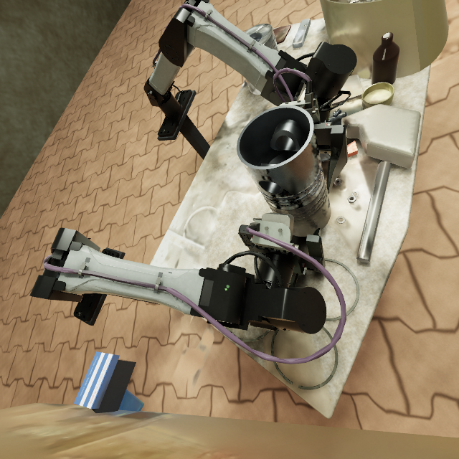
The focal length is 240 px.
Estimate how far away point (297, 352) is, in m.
0.427
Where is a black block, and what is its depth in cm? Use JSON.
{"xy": [107, 402], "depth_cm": 96.4}
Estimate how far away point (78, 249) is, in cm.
31.9
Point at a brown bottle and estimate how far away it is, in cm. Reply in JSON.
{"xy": [385, 57], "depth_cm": 49.5}
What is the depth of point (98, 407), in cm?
92.4
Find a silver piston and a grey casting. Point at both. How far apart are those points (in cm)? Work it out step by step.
Silver piston: pixel (296, 183), depth ≈ 34.0 cm
Grey casting: pixel (394, 123), depth ≈ 46.5 cm
Difference in the image plane ≈ 26.0 cm
Depth difference = 46.5 - 34.0 = 12.5 cm
Straight-line distance = √(difference in the image plane² + depth difference²) = √(26.0² + 12.5²) = 28.8 cm
